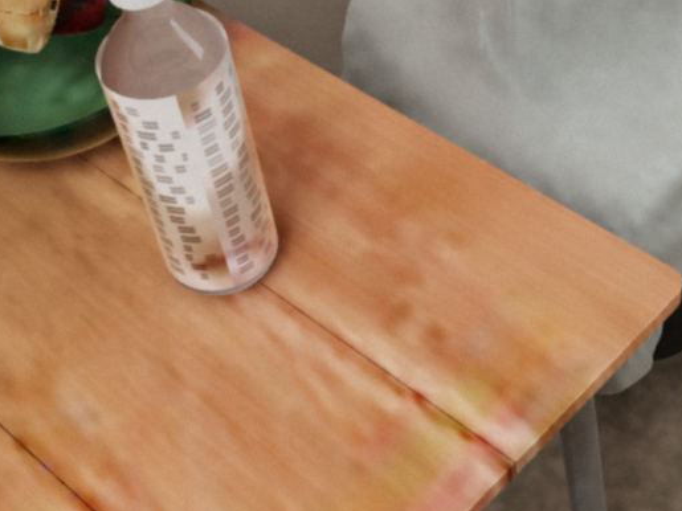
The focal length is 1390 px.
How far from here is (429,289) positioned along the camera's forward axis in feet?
2.497

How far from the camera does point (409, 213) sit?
797 millimetres

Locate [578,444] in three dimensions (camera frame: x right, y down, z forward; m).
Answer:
(0.151, 0.121, 0.898)

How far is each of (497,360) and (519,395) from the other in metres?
0.024

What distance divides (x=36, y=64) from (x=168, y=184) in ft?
0.831

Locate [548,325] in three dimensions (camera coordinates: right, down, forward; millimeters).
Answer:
(109, 37, 736)

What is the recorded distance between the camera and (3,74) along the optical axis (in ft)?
2.964

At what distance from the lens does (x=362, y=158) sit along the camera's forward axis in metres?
0.829

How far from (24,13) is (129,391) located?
22.1 cm

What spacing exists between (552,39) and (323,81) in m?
0.236

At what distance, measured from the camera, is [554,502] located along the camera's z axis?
117.4 centimetres

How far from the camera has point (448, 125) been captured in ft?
3.726

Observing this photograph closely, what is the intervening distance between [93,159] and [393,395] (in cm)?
26.2

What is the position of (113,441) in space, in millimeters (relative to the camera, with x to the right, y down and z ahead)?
(-119, 98, 724)

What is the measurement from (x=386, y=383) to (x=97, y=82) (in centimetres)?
30.0

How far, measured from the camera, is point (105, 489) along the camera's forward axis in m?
0.707

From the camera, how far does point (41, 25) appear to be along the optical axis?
2.616 ft

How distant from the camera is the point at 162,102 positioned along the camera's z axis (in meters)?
0.654
